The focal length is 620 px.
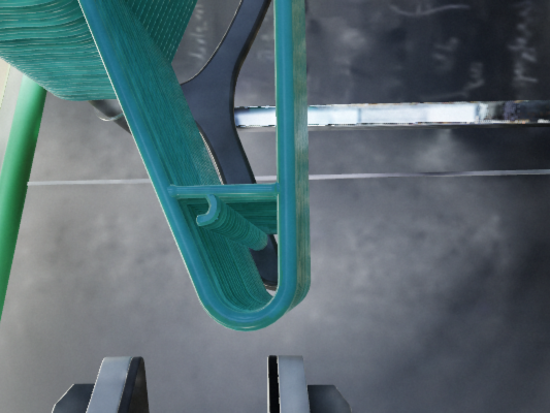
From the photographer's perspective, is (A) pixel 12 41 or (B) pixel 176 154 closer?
(B) pixel 176 154

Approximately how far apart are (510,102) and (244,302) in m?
0.470

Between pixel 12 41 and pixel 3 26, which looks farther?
pixel 12 41

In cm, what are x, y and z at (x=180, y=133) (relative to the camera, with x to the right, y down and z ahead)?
(-6.1, -4.7, 40.0)

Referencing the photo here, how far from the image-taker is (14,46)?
0.418 m

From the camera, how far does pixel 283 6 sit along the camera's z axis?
0.285 metres

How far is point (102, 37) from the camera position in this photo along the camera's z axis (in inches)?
11.49

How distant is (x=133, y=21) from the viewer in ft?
1.358

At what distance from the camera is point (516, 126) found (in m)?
0.696

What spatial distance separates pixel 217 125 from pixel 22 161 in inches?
50.56

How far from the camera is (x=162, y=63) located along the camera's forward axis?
47.6 centimetres

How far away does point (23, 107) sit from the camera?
180.6 centimetres

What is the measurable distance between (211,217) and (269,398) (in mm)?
184

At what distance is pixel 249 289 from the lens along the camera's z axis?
0.400 metres

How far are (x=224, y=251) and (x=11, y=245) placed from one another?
1.420 meters

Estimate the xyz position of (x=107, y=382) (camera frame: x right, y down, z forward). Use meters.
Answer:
(-0.027, 0.029, 0.100)

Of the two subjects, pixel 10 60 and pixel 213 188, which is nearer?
pixel 213 188
